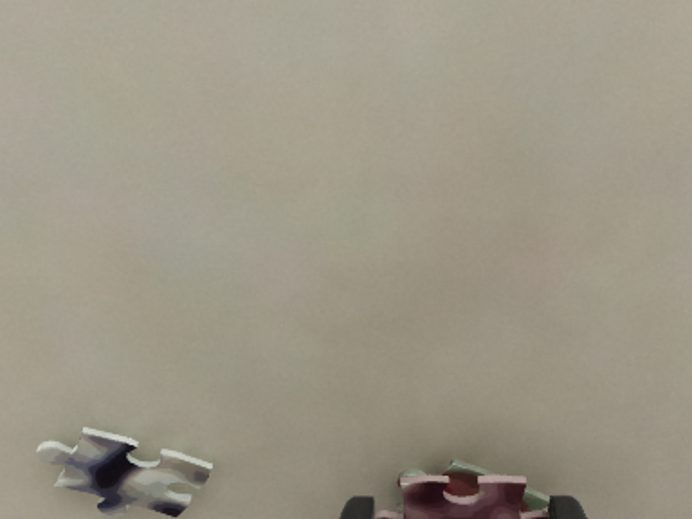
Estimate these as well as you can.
**Estimate the distance from the camera to the spot at (474, 240). Give it in cm.**
11.1 cm

**By how much does the camera's distance to the spot at (269, 509) exceed its distance to the spot at (413, 36)? Give it in cm.**
6.2 cm

**I need the actual distance from the spot at (413, 36) to the spot at (269, 509), not the on-screen one. Give it in cm.**
9.0 cm

**Give me the range from the camera to the spot at (446, 501). Give it in cm.**
11.6 cm

**Say the depth of the spot at (195, 179). Give it in cm.**
10.6 cm

